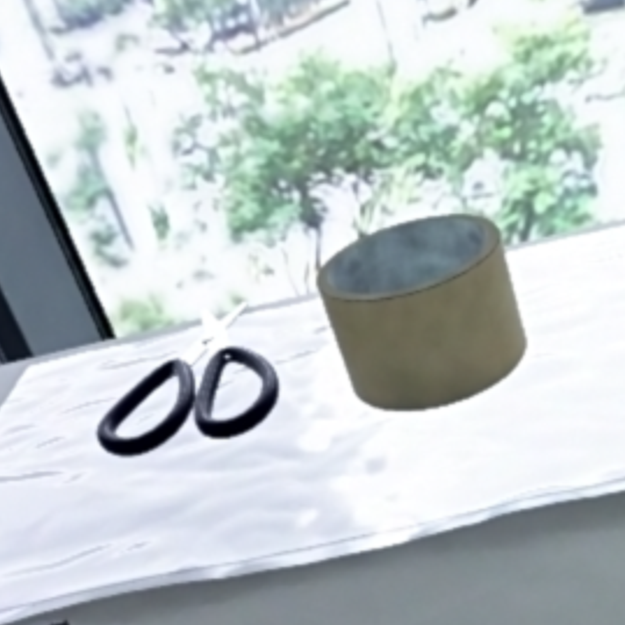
### What's the grasp width for the beige tape roll? Measure in cm.
Somewhere near 8.5 cm.

### As seen in the photo, which lies farther from the camera: the black scissors located at <198, 349> or the plastic bag?
The black scissors is further away.

### Find the depth of the beige tape roll. Measure in cm.
Estimated at 45.9 cm.

